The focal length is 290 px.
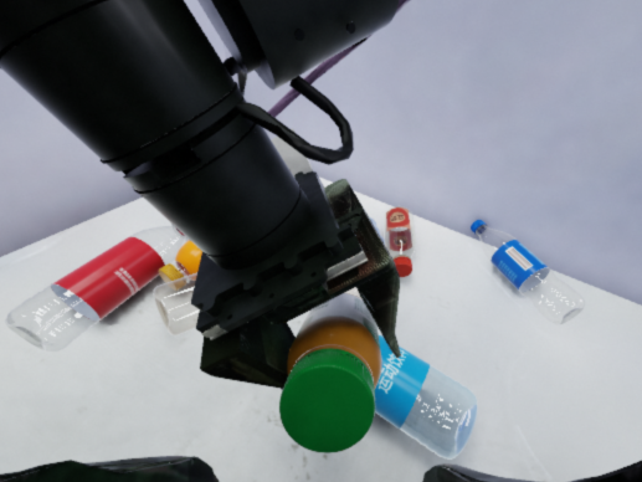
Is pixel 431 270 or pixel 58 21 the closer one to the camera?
pixel 58 21

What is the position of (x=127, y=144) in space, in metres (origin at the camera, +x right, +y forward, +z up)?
(-0.058, 0.105, 0.030)

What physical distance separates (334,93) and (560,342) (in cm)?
60.6

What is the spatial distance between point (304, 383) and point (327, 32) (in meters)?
0.137

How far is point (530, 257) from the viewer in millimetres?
441

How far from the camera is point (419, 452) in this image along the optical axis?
0.298 m

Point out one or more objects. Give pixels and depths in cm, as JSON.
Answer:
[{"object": "clear plastic bottle", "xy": [56, 306], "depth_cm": 37.1}, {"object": "drink container", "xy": [395, 215], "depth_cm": 52.5}]

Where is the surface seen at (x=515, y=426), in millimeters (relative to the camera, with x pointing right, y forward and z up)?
(241, 310, -225)

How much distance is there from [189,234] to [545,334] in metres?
0.516

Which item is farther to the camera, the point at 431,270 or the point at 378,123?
the point at 378,123

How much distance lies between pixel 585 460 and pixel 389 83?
0.619m

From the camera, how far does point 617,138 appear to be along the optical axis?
1.204ft

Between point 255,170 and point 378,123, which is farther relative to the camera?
point 378,123

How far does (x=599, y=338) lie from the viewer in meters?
0.394

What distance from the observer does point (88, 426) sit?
0.334 metres

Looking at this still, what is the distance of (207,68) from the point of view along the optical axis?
10.7cm

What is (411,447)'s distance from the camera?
302 millimetres

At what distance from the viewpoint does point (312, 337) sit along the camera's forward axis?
0.496ft
